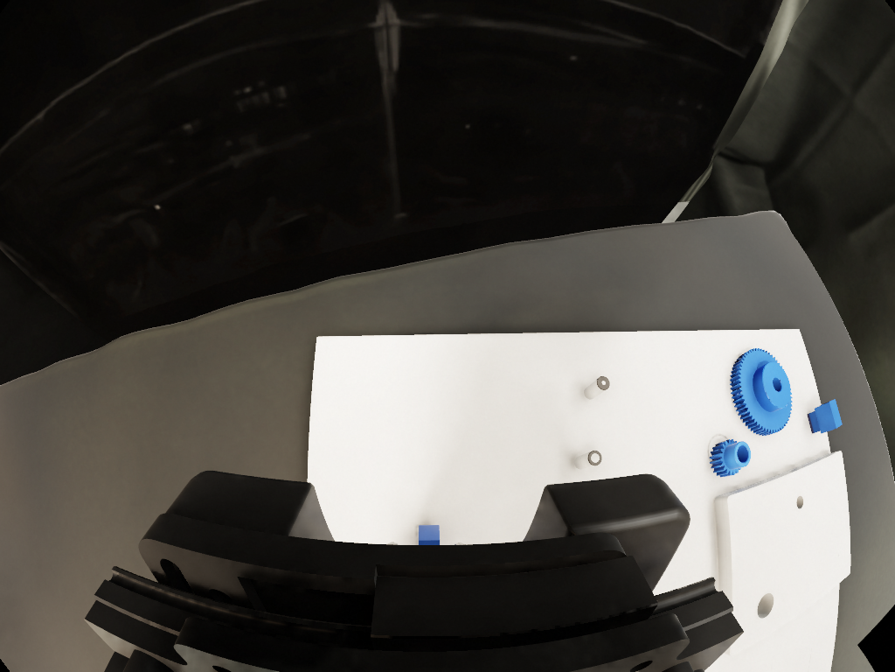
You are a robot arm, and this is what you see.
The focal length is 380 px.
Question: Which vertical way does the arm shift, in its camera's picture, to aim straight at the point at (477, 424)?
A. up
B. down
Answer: A. up

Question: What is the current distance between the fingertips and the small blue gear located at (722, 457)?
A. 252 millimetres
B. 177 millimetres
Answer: B. 177 millimetres

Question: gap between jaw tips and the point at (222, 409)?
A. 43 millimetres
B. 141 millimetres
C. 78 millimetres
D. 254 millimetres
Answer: B. 141 millimetres

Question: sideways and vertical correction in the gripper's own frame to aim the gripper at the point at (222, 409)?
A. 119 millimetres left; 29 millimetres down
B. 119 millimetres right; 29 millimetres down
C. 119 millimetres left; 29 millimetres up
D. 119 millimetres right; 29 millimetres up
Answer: C. 119 millimetres left; 29 millimetres up

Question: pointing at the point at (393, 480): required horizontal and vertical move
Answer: 16 millimetres left; 6 millimetres up

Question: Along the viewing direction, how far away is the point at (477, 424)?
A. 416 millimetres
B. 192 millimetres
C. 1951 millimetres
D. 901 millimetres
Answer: B. 192 millimetres

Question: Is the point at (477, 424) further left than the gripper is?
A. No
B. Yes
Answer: A. No

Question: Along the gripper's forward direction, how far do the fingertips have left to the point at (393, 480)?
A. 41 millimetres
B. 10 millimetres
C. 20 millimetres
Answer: A. 41 millimetres

